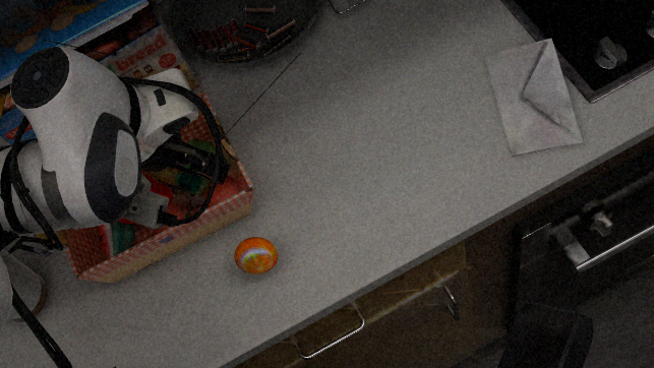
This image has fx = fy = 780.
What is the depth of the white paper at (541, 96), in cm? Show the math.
Real size ≈ 9.3 cm
Edges: (497, 109), (567, 89)
Apparent size = sqrt((567 - 497)^2 + (109 - 89)^2) = 73 px
Depth = focal length * real size / apparent size = 780 * 9.3 / 73 = 99.4 cm
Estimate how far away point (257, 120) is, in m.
1.163
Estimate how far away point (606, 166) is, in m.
1.109
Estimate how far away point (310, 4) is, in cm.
121.5
